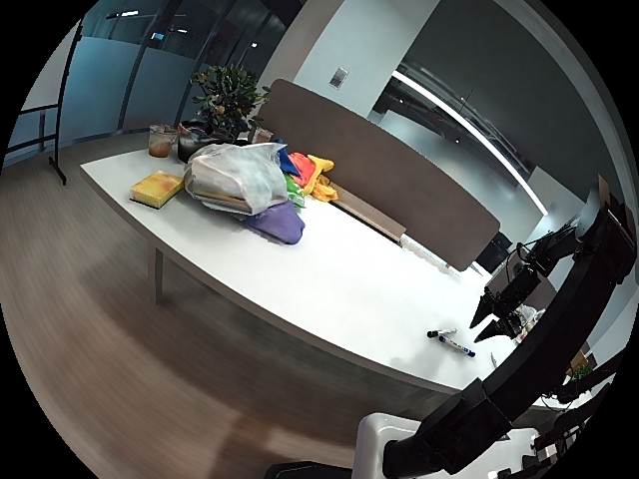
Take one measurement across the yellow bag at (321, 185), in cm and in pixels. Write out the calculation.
Actual span ~ 14.6 cm
Edge pixels: (319, 200), (326, 159)
Span in the image = sqrt((326 - 319)**2 + (200 - 159)**2) = 42 px
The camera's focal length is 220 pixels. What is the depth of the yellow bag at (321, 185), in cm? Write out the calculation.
Depth = focal length * actual span / span in the image = 220 * 14.6 / 42 = 76.5 cm
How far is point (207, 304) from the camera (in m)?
1.025
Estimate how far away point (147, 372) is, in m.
0.592
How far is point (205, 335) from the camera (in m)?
0.886
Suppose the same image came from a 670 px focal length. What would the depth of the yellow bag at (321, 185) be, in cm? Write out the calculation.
Depth = focal length * actual span / span in the image = 670 * 14.6 / 42 = 232.9 cm
